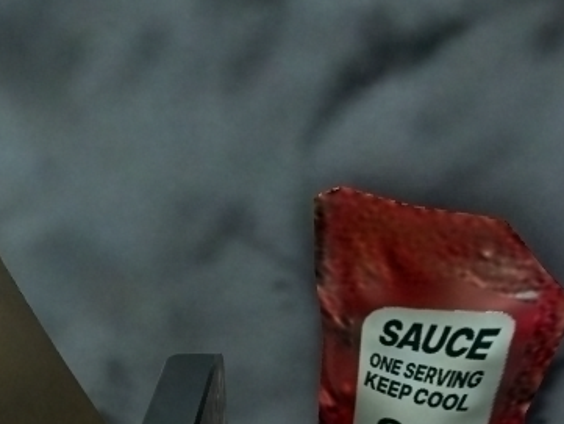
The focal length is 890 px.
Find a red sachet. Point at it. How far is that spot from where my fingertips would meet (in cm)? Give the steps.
Where the fingertips would meet: pixel (448, 401), depth ≈ 11.7 cm
Red sachet: pixel (449, 305), depth ≈ 13.6 cm
Forward = object depth - fingertip depth = 13.6 - 11.7 = 1.9 cm
Right of the fingertips ≈ 0.2 cm
Down from the fingertips ≈ -0.9 cm
Total distance = √(forward² + right² + down²) = √(1.9² + 0.2² + (-0.9)²) = 2.1 cm
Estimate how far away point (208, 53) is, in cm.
12.3
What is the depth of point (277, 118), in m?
0.128
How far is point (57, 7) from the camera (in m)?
0.120
